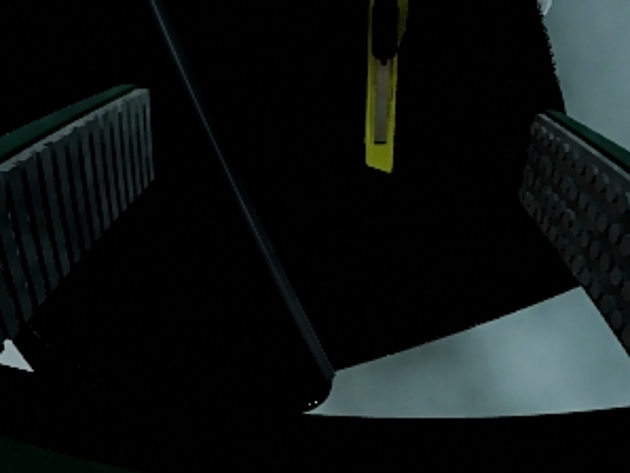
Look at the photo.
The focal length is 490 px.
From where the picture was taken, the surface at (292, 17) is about 8 in away.
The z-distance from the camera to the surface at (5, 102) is 6 in.
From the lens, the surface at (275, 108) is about 9 in away.
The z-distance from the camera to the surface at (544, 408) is 12 in.
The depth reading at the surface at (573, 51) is 8 in.
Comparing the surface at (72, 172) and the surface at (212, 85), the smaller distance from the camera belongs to the surface at (72, 172).
